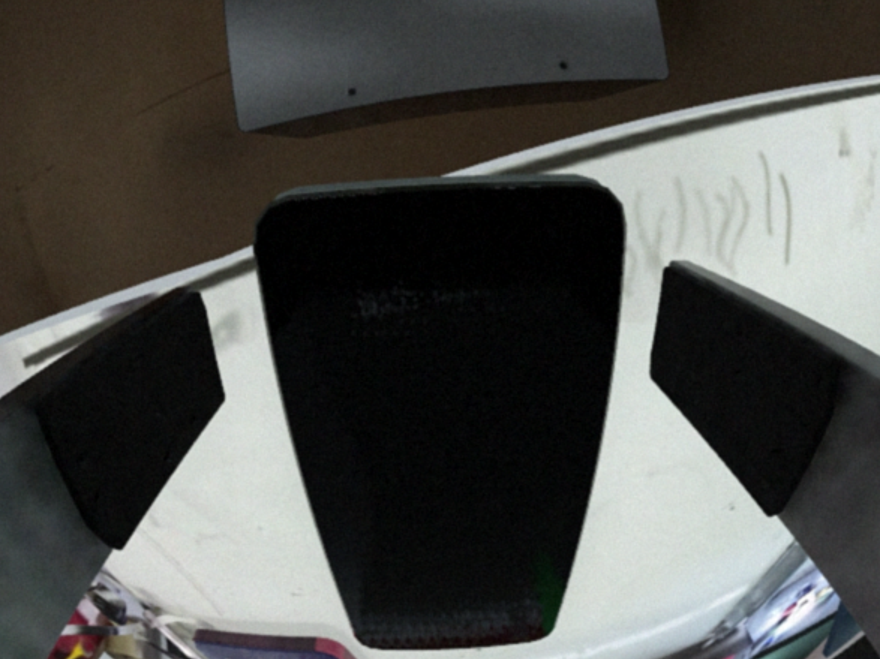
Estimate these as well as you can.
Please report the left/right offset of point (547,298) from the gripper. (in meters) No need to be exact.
0.02 right
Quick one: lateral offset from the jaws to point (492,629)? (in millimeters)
21 right
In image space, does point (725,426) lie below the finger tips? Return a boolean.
True
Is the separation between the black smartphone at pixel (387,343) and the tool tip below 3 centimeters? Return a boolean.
True
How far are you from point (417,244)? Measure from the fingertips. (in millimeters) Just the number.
18
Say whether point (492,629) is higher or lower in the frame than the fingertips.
Lower
